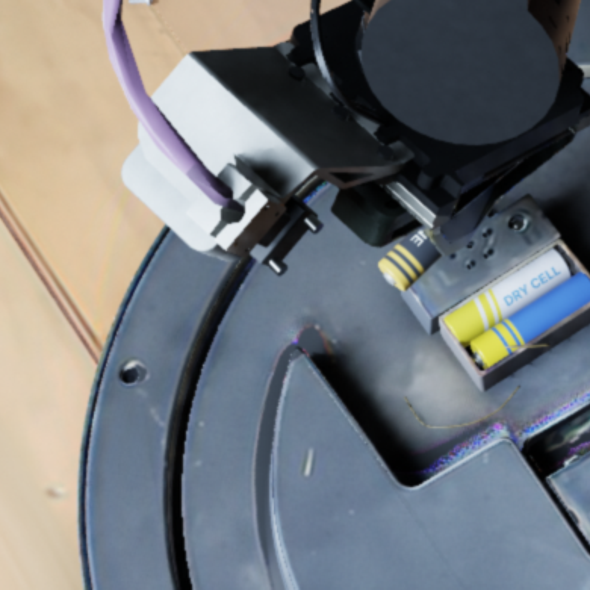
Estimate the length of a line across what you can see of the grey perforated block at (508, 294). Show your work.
Actual span: about 5.7 cm
Endpoints: (446, 342), (568, 248)
Span in pixels = sqrt((568 - 446)^2 + (342 - 248)^2) = 154 px
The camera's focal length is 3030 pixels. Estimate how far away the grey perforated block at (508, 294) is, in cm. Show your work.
Depth = focal length * actual span / span in pixels = 3030 * 5.7 / 154 = 112.1 cm
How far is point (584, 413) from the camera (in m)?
1.092
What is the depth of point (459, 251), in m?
1.106
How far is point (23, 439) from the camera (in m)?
1.140
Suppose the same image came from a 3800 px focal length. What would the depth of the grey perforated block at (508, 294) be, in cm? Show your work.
Depth = focal length * actual span / span in pixels = 3800 * 5.7 / 154 = 140.6 cm
